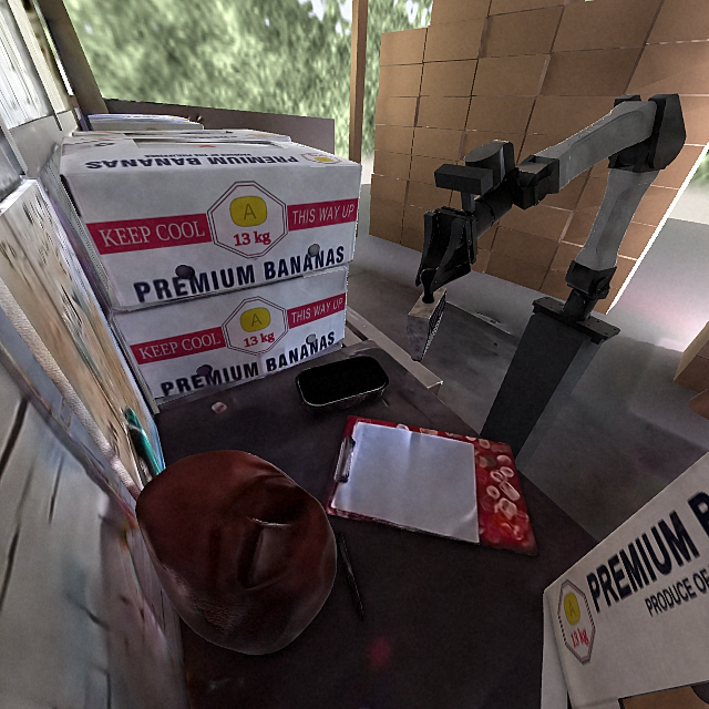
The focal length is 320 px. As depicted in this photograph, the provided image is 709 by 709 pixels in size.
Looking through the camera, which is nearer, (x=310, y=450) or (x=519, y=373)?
(x=310, y=450)

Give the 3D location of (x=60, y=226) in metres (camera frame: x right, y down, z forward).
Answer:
(-0.396, -0.172, 0.430)

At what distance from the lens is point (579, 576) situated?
0.390m

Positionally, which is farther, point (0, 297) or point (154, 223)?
point (154, 223)

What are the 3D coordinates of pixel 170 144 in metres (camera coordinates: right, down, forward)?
(-0.370, -0.421, 0.641)

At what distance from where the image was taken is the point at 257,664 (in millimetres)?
412

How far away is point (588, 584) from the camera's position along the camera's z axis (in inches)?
14.62

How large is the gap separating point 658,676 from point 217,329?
0.771 metres

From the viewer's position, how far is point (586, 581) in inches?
14.81

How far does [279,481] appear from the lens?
1.372ft

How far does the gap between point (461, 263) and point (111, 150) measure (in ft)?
2.056

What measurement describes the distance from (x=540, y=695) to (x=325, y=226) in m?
0.825

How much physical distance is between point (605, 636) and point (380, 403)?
1.660ft

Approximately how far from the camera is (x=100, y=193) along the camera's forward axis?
0.477 metres

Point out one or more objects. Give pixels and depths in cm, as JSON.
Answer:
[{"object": "clipboard", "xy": [409, 464], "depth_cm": 62.5}, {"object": "stamp", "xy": [423, 331], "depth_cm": 57.6}, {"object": "reddish-brown pouch", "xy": [208, 511], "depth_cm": 35.5}, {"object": "banana carton", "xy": [274, 197], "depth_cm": 61.5}]

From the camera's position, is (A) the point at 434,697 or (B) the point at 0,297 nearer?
(B) the point at 0,297

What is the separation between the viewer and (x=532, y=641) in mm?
430

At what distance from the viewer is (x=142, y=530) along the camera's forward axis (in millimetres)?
320
